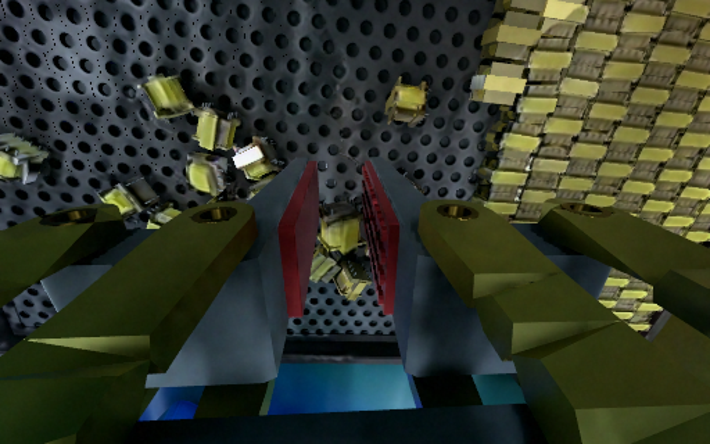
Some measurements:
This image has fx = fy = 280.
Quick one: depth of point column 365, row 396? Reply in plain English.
I'd estimate 22.9 centimetres.
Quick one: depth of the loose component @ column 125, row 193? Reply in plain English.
I'd estimate 12.5 centimetres.
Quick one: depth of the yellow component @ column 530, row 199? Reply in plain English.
I'd estimate 14.1 centimetres.
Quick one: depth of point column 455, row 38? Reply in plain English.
I'd estimate 12.4 centimetres.
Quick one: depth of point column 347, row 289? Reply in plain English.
I'd estimate 15.5 centimetres.
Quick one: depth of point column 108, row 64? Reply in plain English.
I'd estimate 11.9 centimetres.
